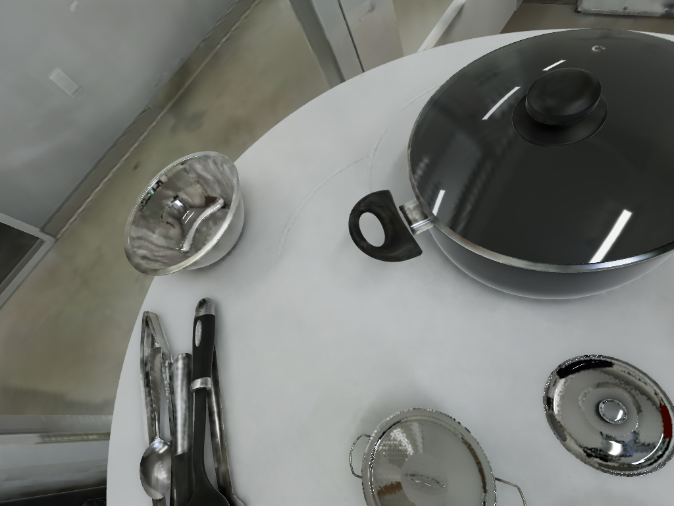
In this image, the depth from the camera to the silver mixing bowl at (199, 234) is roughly 22in.
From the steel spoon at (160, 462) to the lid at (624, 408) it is 19in.
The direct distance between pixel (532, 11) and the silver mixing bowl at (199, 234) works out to 66in.
